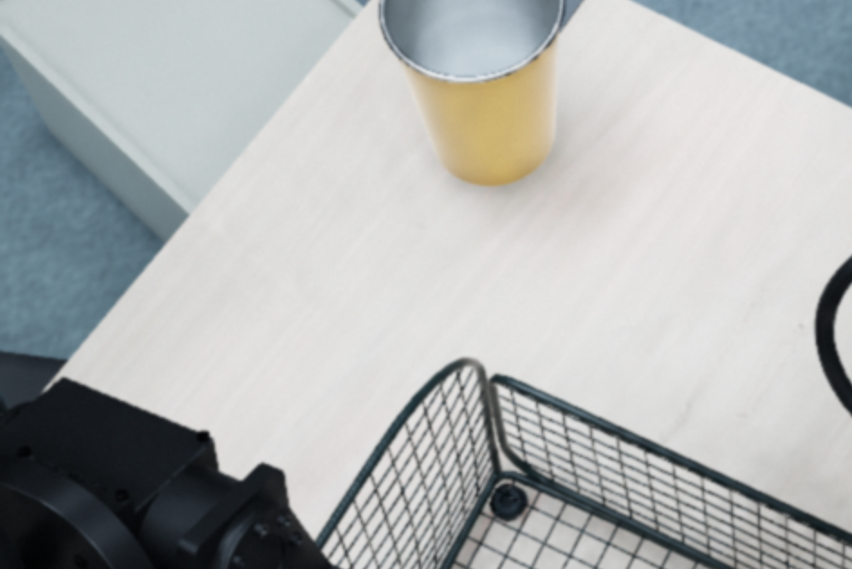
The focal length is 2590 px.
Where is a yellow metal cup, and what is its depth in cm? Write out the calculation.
Pixel: (468, 80)
Endpoints: (397, 57), (557, 57)
Span in pixels = 557 − 397 = 160 px
Real span ≈ 7.7 cm
Distance from the camera = focal length × real span ÷ span in pixels = 2590 × 7.7 ÷ 160 = 124.6 cm
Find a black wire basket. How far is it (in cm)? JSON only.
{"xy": [504, 508], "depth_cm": 115.1}
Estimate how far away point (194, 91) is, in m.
1.858
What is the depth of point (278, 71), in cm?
186.3
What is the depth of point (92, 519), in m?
0.708
